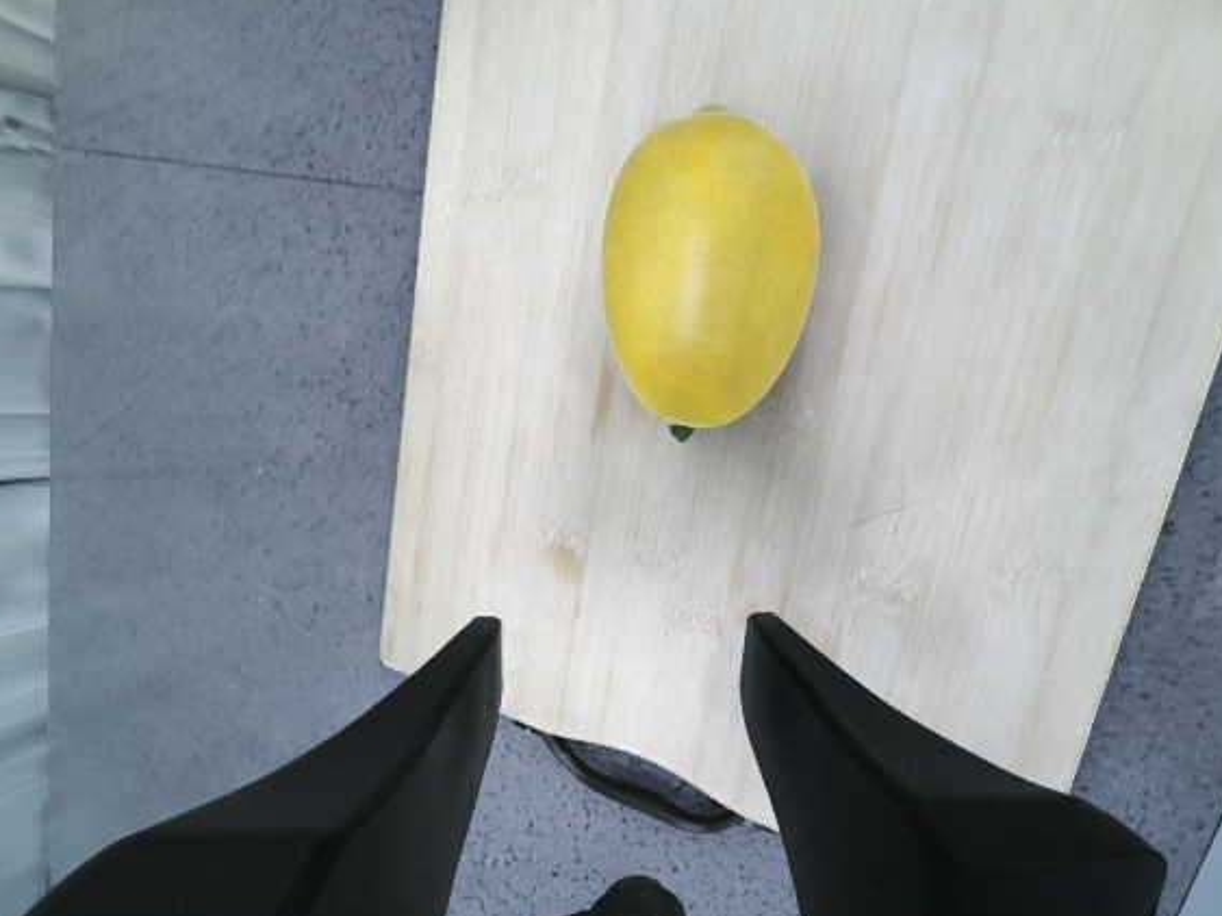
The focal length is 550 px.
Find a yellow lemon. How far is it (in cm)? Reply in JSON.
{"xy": [717, 226], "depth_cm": 13.0}
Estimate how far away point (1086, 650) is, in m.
0.167
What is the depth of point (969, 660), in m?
0.178
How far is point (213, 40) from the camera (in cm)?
28.4
